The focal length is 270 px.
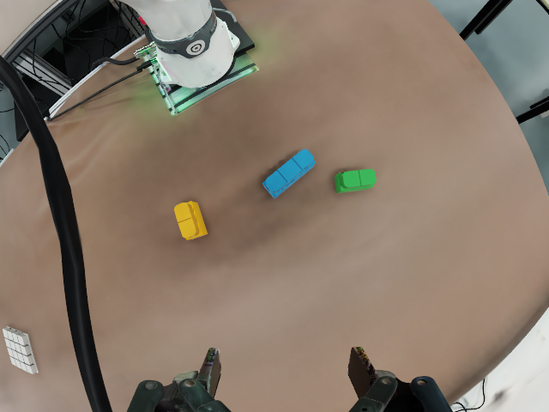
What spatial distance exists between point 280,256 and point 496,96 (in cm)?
69.4

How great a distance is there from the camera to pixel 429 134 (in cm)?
49.3

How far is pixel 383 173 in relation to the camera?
48.9cm

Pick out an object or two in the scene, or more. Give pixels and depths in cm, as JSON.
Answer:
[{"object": "green block", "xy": [358, 178], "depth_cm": 43.2}, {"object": "blue block", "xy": [286, 180], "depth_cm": 43.4}, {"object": "yellow block", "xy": [193, 220], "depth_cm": 43.6}]

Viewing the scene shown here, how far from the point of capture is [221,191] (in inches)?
19.39

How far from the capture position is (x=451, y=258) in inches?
18.61

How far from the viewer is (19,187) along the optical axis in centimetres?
50.7

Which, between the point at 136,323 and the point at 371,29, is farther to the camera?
the point at 371,29

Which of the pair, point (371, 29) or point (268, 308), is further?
point (371, 29)

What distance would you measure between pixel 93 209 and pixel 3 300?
52.4 cm

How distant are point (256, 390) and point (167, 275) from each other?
0.299 metres

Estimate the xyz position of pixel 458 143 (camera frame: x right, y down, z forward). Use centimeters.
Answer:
(41.1, -13.9, 49.1)

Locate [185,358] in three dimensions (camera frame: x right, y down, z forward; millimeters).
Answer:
(-182, 312, 469)

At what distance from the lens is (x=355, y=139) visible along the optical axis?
0.495 m

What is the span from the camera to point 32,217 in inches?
19.66

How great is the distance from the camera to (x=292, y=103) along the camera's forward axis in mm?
503

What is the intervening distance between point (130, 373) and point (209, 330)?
9.70 inches
